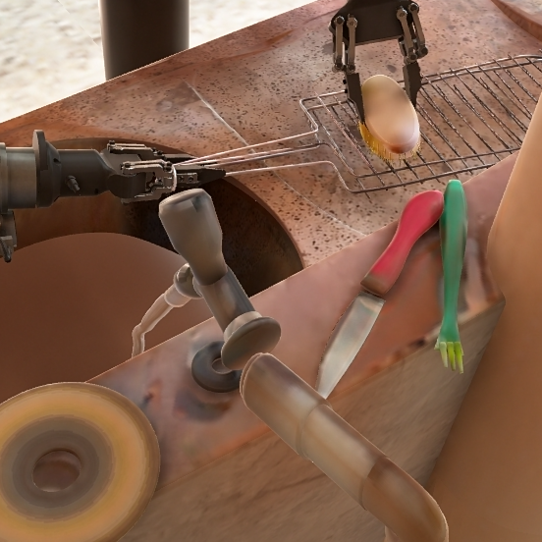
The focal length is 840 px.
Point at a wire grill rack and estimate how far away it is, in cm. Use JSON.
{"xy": [512, 76], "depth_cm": 104.4}
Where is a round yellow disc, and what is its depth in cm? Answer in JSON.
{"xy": [125, 490], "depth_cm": 36.7}
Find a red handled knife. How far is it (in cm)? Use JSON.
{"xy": [387, 270], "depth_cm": 44.6}
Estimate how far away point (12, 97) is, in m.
2.593
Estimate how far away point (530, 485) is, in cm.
49.9
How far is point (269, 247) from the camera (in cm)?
89.4
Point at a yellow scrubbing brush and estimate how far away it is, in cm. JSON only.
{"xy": [390, 132], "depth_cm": 87.7}
